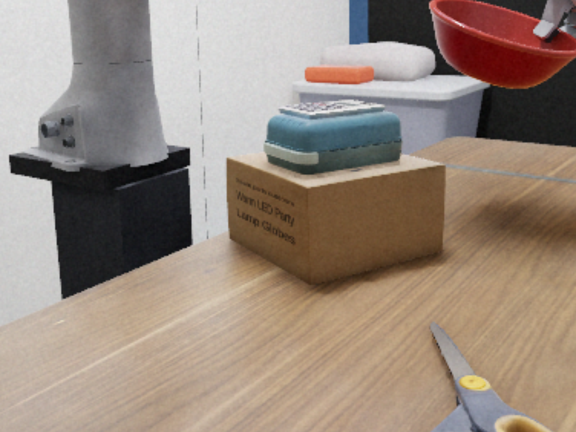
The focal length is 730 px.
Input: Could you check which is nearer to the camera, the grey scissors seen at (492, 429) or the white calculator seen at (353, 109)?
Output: the grey scissors
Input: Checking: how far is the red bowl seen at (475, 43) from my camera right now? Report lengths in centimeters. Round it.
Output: 70 cm
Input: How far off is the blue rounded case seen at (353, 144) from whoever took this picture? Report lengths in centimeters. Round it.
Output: 65 cm
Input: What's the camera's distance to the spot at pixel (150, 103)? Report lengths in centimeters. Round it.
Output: 100 cm
